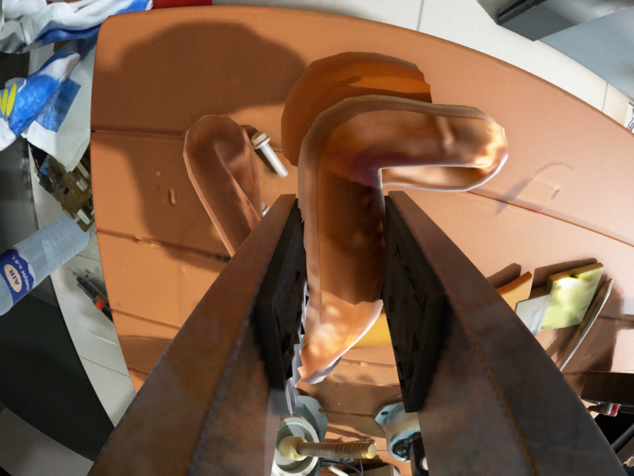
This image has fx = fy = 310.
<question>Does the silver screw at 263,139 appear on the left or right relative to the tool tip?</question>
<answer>left</answer>
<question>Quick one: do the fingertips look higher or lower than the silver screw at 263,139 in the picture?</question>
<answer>lower</answer>
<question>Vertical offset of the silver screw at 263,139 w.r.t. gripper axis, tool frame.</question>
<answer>up by 2.1 centimetres</answer>
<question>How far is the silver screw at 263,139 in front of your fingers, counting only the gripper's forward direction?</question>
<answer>around 4.7 centimetres</answer>
